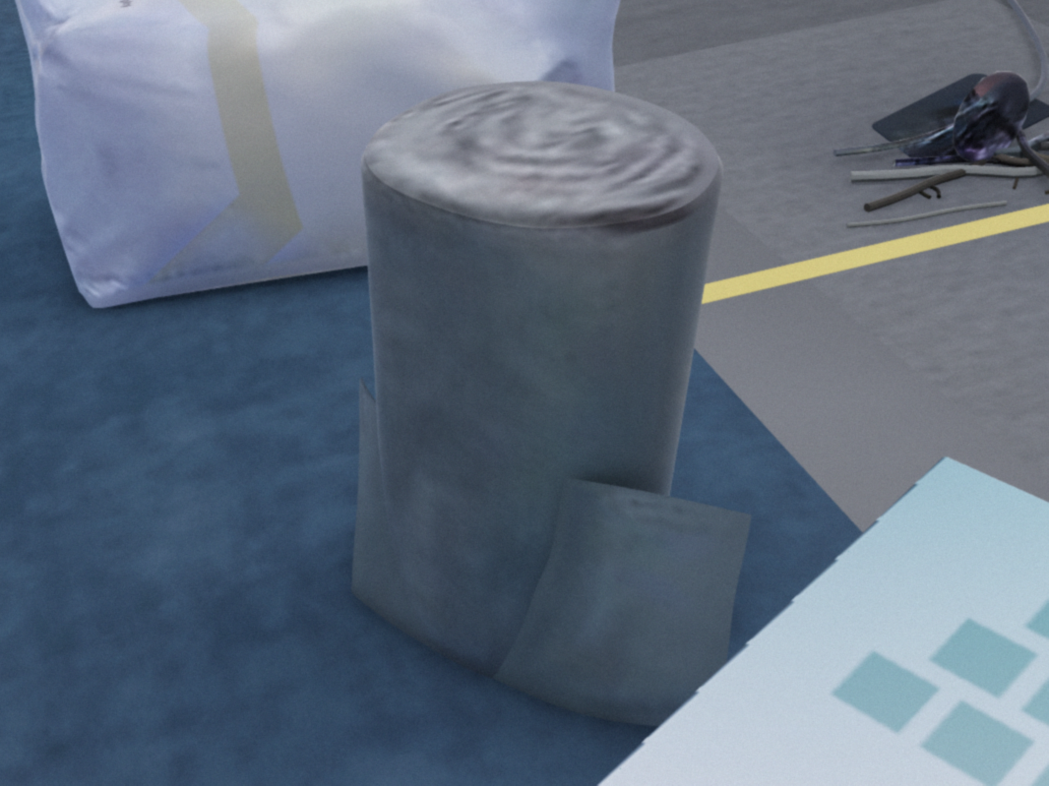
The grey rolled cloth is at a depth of twenty-seven centimetres.
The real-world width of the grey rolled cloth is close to eight centimetres.
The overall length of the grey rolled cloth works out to fourteen centimetres.
